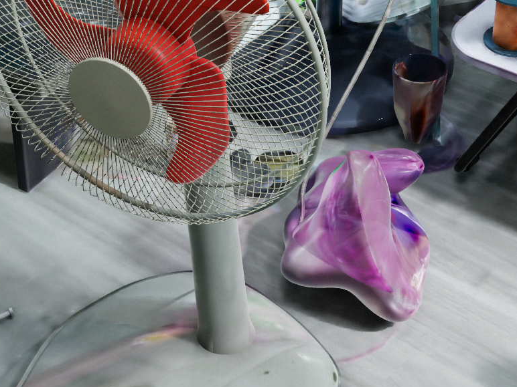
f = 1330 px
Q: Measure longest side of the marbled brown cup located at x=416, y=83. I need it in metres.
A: 0.13 m
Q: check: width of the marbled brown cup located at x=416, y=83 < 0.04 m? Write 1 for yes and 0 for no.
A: 0
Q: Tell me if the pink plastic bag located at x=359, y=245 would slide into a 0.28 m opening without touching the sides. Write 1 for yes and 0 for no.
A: 1
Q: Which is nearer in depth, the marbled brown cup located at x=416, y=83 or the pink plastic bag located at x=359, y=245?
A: the pink plastic bag
